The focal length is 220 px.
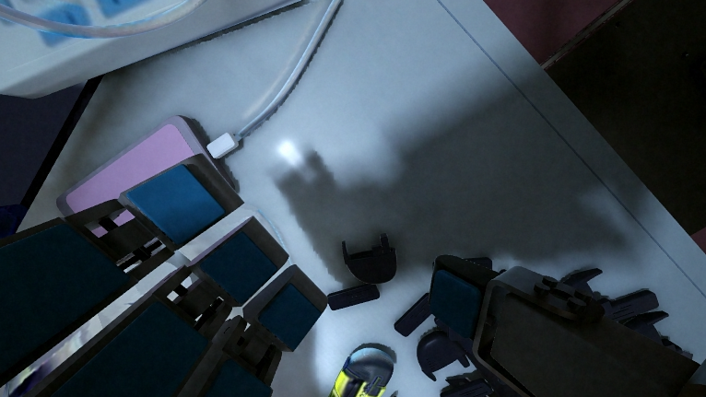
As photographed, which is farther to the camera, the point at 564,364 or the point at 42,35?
the point at 42,35

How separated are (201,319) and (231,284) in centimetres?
1.7

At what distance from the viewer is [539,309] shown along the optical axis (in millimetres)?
68

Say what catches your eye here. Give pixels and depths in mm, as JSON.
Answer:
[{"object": "dark navy end cap", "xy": [428, 350], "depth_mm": 170}, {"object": "loose end cap", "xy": [383, 270], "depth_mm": 158}, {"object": "white cable", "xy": [331, 12], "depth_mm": 134}]

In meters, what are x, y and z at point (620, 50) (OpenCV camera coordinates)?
(0.540, -0.299, 0.448)

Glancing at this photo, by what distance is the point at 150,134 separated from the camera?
15.2 cm

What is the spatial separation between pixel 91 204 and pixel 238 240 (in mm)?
173

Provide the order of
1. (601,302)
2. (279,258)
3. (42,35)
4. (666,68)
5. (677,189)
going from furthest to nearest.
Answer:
(677,189) → (666,68) → (601,302) → (42,35) → (279,258)

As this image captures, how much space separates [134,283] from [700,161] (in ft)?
3.023

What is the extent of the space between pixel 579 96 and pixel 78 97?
78.0 centimetres

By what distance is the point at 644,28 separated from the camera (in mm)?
438

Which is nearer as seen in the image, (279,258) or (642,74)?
(279,258)

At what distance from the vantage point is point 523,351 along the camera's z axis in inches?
2.79

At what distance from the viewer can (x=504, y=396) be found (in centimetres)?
18.0

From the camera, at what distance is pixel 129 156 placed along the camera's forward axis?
15.6cm

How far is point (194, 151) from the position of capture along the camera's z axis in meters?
0.152

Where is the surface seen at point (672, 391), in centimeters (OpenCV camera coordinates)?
(6.7, 4.1, 4.6)

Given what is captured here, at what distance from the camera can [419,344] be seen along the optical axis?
17.5cm
